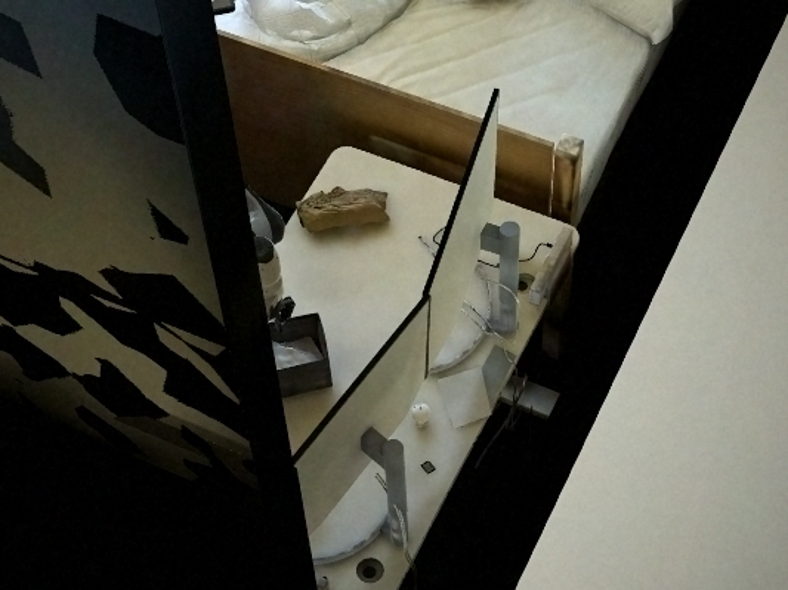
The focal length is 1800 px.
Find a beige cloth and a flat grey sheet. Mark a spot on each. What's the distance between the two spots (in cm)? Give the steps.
Beige cloth: pixel (367, 201), depth ≈ 474.8 cm
Flat grey sheet: pixel (490, 371), depth ≈ 453.6 cm
Offset across the image ≈ 53.6 cm
Depth offset = 474.8 − 453.6 = 21.2 cm
Distance = √(offset across the image² + depth offset²) = √(53.6² + 21.2²) = 57.6 cm
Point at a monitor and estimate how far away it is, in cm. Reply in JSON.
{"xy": [349, 450], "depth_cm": 396.7}
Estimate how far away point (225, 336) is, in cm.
249.4
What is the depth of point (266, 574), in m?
3.299
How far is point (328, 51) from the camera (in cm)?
530.8
